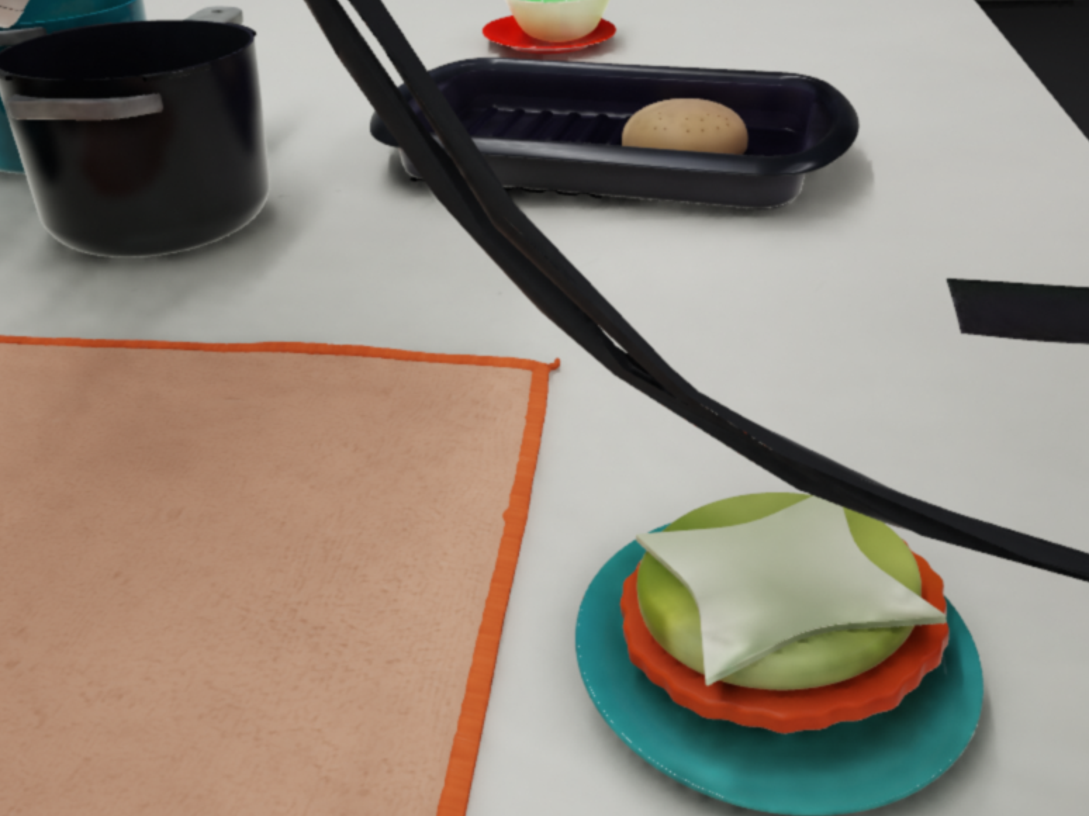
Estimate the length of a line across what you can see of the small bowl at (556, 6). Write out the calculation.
Real span ≈ 7.0 cm
Edge pixels: (509, 7), (606, 7)
Span in the image = 606 - 509 = 97 px
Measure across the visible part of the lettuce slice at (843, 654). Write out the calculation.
Real span ≈ 4.2 cm
Edge pixels: (729, 683), (907, 638)
Span in the image = √((907 - 729)² + (683 - 638)²) = 184 px
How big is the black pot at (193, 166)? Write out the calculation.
Real span ≈ 10.6 cm
Edge pixels: (19, 155), (262, 119)
Span in the image = √((262 - 19)² + (155 - 119)²) = 246 px
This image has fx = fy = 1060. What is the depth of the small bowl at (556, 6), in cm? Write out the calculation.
Distance = focal length × real span / span in the image = 1060 × 7.0 / 97 = 76.5 cm
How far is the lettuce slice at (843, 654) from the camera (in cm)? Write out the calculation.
Distance = focal length × real span / span in the image = 1060 × 4.2 / 184 = 24.2 cm
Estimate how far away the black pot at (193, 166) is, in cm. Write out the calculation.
Distance = focal length × real span / span in the image = 1060 × 10.6 / 246 = 45.7 cm
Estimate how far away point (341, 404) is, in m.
0.379
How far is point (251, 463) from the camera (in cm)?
35.1
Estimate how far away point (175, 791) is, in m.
0.244
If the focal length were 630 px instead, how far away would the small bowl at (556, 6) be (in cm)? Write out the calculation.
Distance = focal length × real span / span in the image = 630 × 7.0 / 97 = 45.5 cm
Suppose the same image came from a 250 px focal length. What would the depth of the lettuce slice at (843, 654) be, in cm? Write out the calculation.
Distance = focal length × real span / span in the image = 250 × 4.2 / 184 = 5.7 cm
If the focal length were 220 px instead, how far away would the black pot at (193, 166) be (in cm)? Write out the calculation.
Distance = focal length × real span / span in the image = 220 × 10.6 / 246 = 9.5 cm
